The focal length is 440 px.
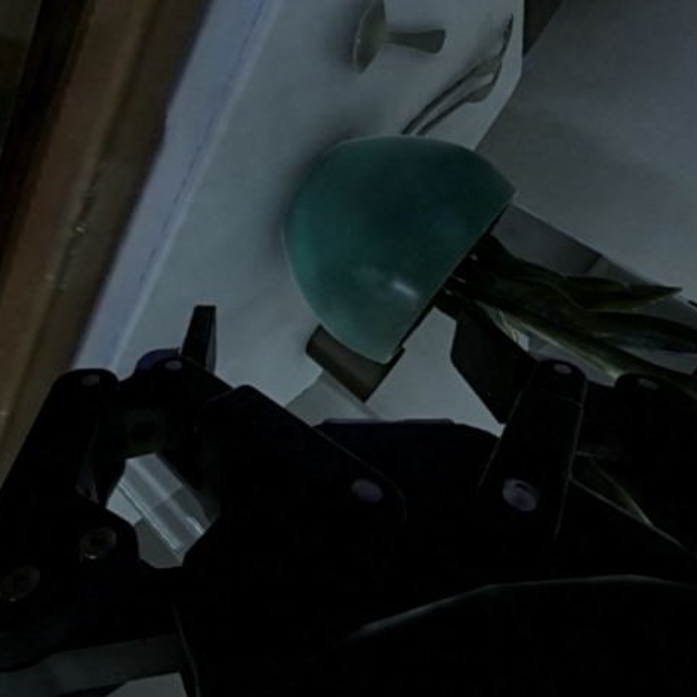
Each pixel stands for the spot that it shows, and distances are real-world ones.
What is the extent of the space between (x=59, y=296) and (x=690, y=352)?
13.49 inches

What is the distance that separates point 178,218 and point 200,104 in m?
0.050

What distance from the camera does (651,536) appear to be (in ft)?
0.292

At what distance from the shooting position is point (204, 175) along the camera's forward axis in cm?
17.4

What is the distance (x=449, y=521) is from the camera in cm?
8.2

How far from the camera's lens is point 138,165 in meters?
0.180

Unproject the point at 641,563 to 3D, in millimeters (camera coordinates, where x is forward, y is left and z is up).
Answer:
(84, -41, -29)

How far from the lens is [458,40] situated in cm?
32.2

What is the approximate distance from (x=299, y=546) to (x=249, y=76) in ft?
0.550

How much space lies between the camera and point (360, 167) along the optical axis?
9.15 inches

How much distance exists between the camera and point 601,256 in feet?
1.534

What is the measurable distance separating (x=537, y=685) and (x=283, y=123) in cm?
21.7

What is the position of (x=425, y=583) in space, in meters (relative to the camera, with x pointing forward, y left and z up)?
(0.072, -0.008, -0.031)

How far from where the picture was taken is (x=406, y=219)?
0.219 metres
